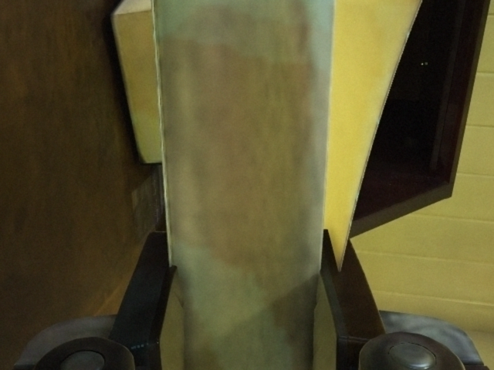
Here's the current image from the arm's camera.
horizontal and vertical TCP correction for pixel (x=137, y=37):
6.1 cm to the left, 2.5 cm up
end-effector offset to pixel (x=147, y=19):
5.4 cm to the left, 3.5 cm up, 23.0 cm forward
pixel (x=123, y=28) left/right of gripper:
left
